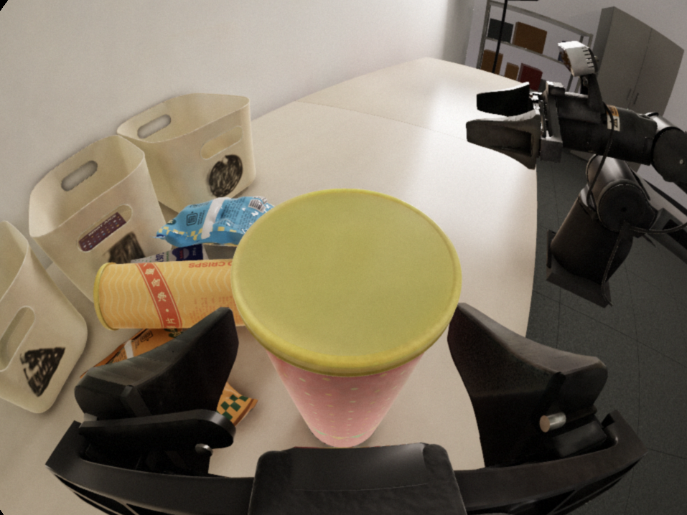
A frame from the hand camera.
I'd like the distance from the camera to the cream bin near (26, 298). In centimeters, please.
The camera is 16.7 centimeters from the cream bin near (26, 298).
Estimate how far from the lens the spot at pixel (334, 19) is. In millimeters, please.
The spot at pixel (334, 19) sits about 750 millimeters away.
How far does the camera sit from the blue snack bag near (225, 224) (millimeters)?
Looks like 287 millimeters.
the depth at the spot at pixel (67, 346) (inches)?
8.8 inches, roughly.
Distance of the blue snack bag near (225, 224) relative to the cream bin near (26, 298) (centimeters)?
approx 23.6 centimeters
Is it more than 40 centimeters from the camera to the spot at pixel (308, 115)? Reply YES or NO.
YES
